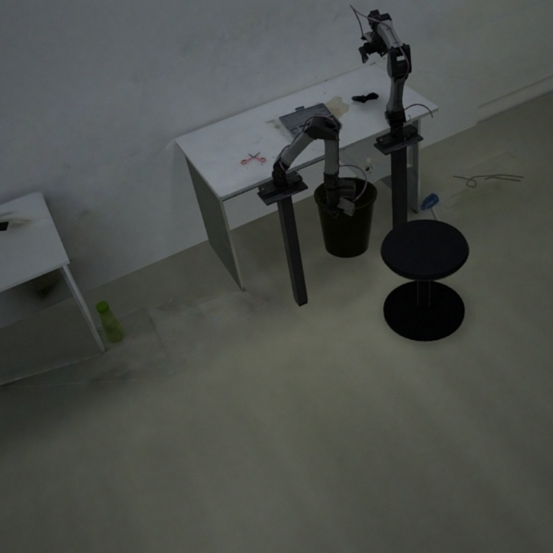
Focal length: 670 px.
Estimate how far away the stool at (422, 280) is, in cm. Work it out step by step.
Physical size ≈ 58.3 cm
Opposite edges: (418, 341), (427, 219)
Size in pixels = √((427 - 418)² + (341 - 219)²) = 122 px
Distance from the camera = focal length · physical size / size in pixels = 670 · 58.3 / 122 = 320.2 cm
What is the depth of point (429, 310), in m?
3.326
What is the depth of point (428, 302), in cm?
330.4
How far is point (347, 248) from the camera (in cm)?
323.3
